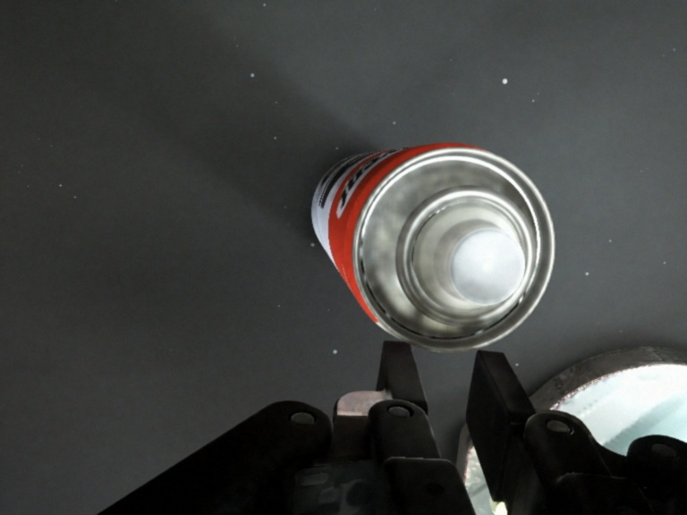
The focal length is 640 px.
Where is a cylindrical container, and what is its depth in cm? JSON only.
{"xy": [465, 275], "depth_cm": 13.0}
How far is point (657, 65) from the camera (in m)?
0.279
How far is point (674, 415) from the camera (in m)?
0.301
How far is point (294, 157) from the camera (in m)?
0.290
